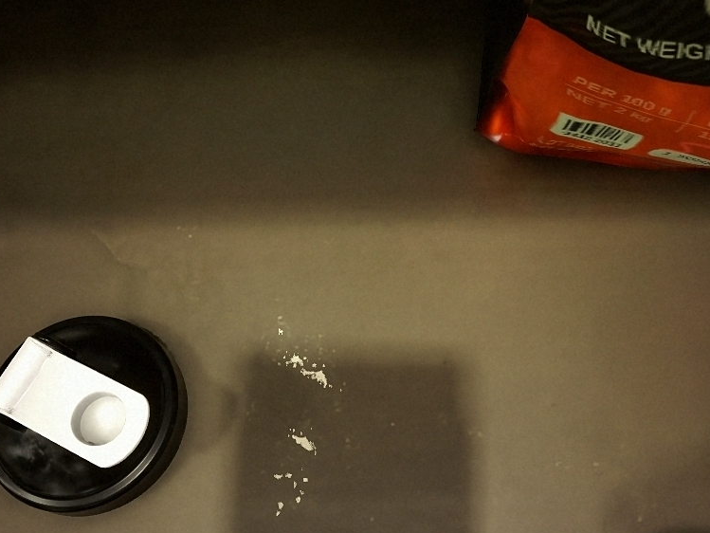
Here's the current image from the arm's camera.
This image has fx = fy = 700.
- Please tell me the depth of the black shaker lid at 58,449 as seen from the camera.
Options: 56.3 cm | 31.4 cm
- 31.4 cm
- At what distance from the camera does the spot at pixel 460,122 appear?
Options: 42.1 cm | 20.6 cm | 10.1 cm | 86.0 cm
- 42.1 cm
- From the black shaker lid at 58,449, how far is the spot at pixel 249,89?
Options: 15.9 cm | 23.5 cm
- 23.5 cm
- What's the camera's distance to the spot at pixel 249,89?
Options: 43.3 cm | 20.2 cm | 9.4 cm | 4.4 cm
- 43.3 cm
